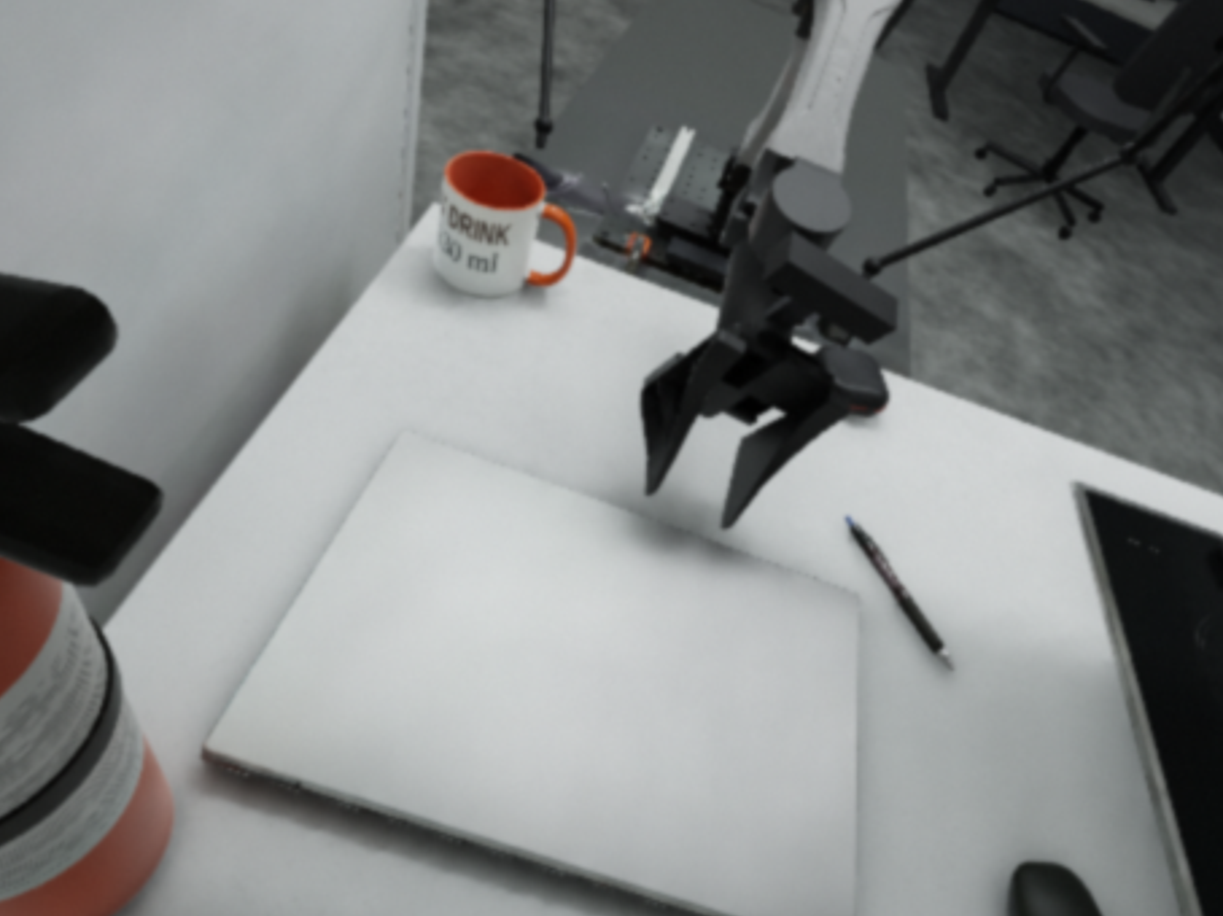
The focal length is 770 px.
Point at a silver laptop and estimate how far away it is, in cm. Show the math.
Location: (658, 744)
Opposite edges: (296, 592), (859, 771)
Size in the image = √((859 - 296)² + (771 - 592)²) = 591 px
Actual size ≈ 35.5 cm
Depth = focal length × actual size / size in the image = 770 × 35.5 / 591 = 46.3 cm
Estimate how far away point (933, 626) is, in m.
0.60
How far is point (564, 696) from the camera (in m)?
0.45
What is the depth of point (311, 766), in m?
0.39
